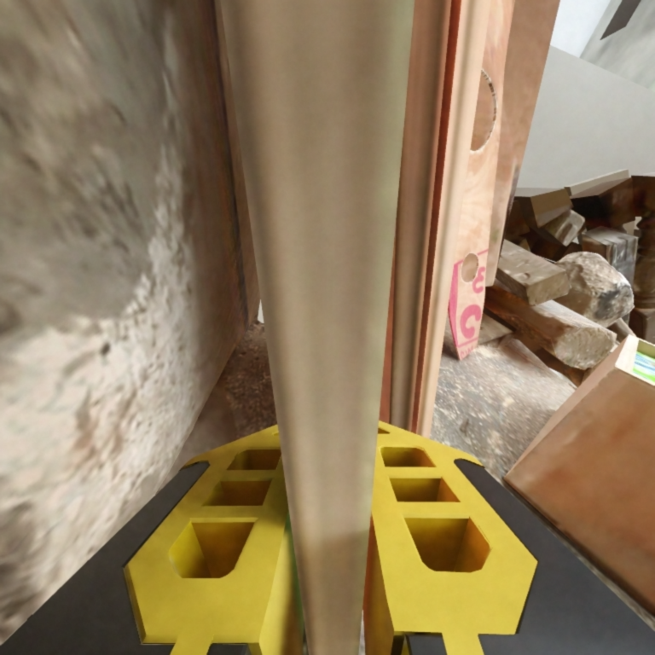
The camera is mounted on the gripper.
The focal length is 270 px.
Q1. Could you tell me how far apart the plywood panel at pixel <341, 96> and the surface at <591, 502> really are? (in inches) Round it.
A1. They're about 17 inches apart.

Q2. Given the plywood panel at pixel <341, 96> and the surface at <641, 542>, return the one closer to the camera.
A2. The plywood panel at pixel <341, 96> is nearer.

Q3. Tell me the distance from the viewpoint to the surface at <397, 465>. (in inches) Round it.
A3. The depth is 3 inches.

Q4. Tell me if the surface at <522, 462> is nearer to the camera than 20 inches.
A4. yes

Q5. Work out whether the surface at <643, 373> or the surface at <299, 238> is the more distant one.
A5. The surface at <643, 373> is more distant.

